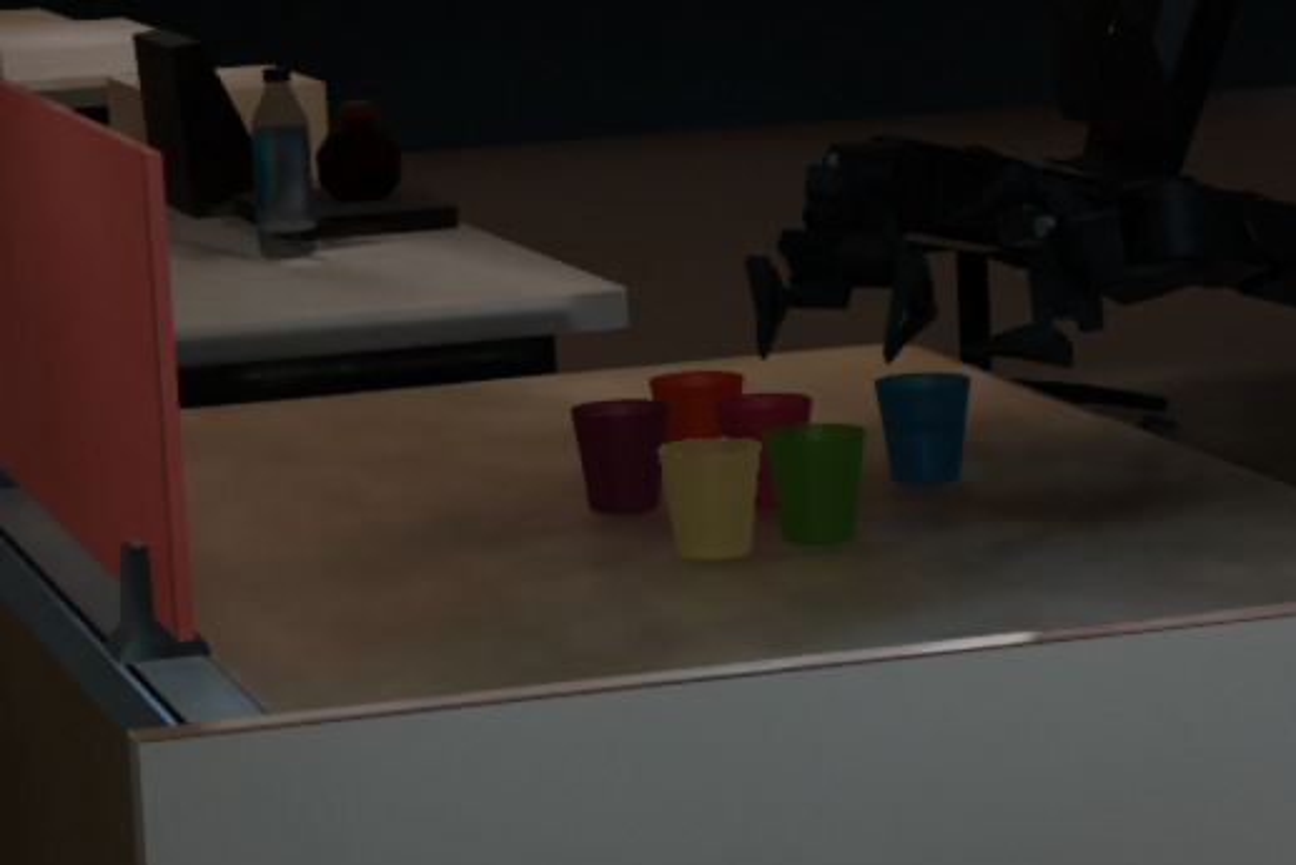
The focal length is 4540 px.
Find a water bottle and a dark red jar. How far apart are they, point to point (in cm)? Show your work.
Water bottle: pixel (287, 236), depth: about 506.5 cm
Dark red jar: pixel (374, 161), depth: about 535.4 cm
Gap across the image: about 12.4 cm
Depth gap = 535.4 - 506.5 = 28.9 cm
Straight-line distance = sqrt(gap across the image^2 + depth gap^2) = sqrt(12.4^2 + 28.9^2) = 31.4 cm
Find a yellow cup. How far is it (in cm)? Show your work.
Position in the image: (713, 525)
Edge pixels: (666, 497), (754, 497)
Apparent size = 754 - 666 = 88 px
Physical size: about 6.6 cm
Distance = focal length * physical size / apparent size = 4540 * 6.6 / 88 = 340.5 cm
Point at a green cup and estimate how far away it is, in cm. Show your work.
Position in the image: (825, 465)
Edge pixels: (772, 483), (859, 483)
Apparent size = 859 - 772 = 87 px
Physical size: about 6.7 cm
Distance = focal length * physical size / apparent size = 4540 * 6.7 / 87 = 349.6 cm
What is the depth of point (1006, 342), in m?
3.37
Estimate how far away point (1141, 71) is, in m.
3.84
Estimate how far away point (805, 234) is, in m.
3.58
